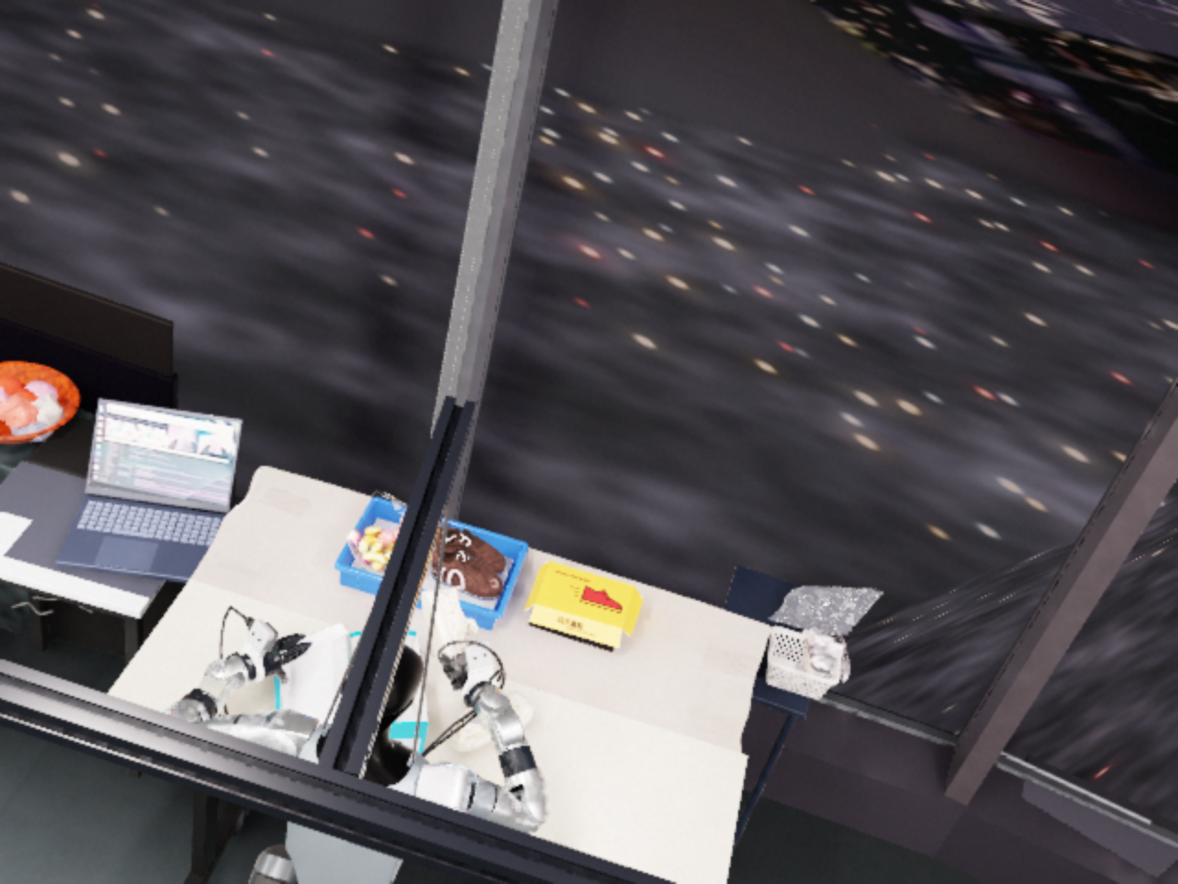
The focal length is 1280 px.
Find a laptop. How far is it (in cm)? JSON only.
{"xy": [159, 453], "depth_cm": 300.5}
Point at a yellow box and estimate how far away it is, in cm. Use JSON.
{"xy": [571, 614], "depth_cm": 271.1}
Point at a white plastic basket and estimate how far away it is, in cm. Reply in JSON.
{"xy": [818, 662], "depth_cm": 293.2}
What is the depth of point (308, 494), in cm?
294.0
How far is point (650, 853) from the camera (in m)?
2.376
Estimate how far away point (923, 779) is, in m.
3.396
